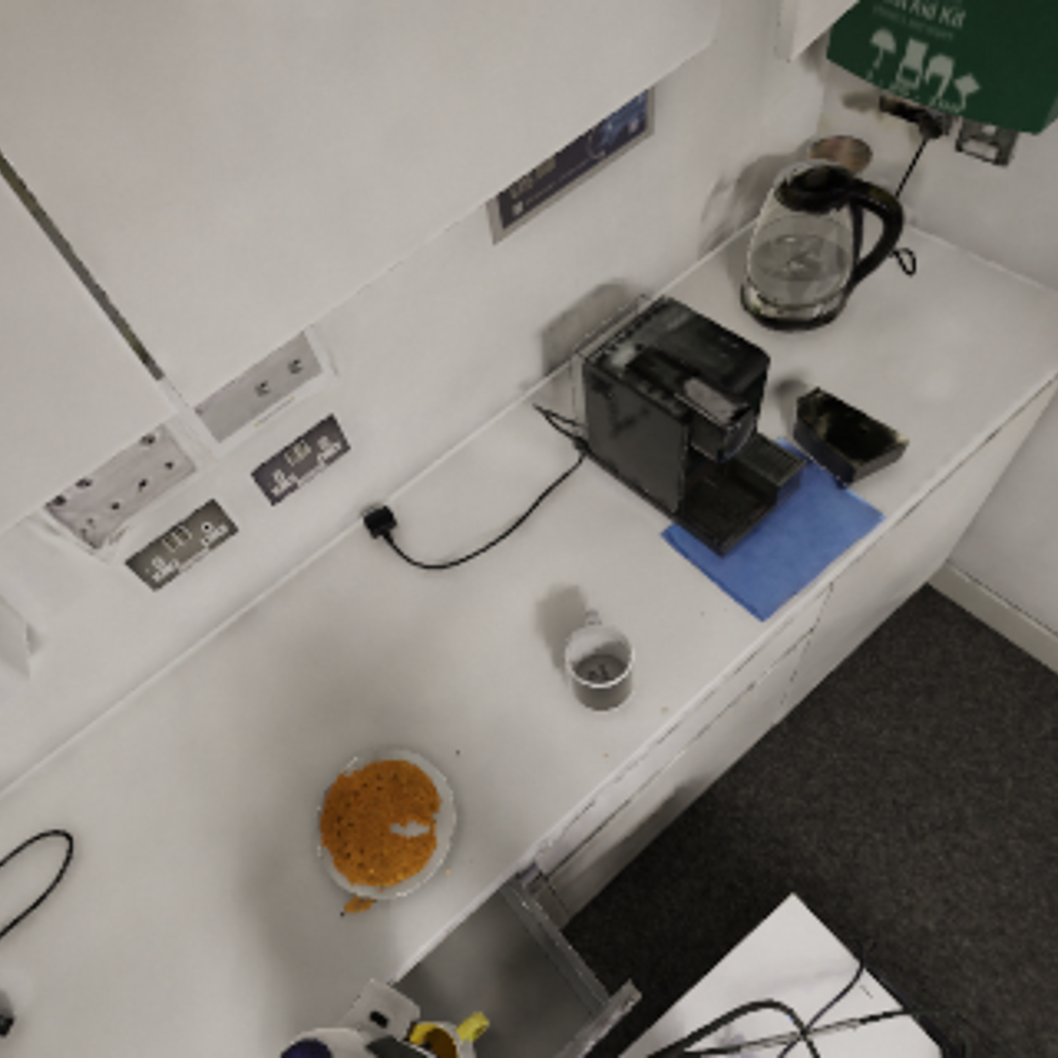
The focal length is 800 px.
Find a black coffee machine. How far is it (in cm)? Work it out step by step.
Position in the image: (659, 365)
Edges: (587, 337), (793, 491)
Span in the image = sqrt((793 - 587)**2 + (491 - 337)**2) = 257 px
Real span ~ 37.0 cm
Depth = focal length * real span / span in the image = 800 * 37.0 / 257 = 115.2 cm
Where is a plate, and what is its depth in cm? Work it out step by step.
Position in the image: (428, 814)
Edges: (386, 751), (386, 898)
Span in the image = 898 - 751 = 147 px
Real span ~ 18.5 cm
Depth = focal length * real span / span in the image = 800 * 18.5 / 147 = 100.7 cm
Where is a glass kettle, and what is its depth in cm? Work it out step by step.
Position in the image: (811, 219)
Edges: (777, 330), (854, 175)
Span in the image = sqrt((854 - 777)**2 + (330 - 175)**2) = 173 px
Real span ~ 26.2 cm
Depth = focal length * real span / span in the image = 800 * 26.2 / 173 = 121.2 cm
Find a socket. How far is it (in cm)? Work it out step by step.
Position in the image: (269, 477)
Edges: (261, 489), (343, 430)
Span in the image = sqrt((343 - 261)**2 + (489 - 430)**2) = 101 px
Real span ~ 14.7 cm
Depth = focal length * real span / span in the image = 800 * 14.7 / 101 = 116.4 cm
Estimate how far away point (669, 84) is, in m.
1.158
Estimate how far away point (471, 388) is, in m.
1.304
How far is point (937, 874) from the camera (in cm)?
168.2
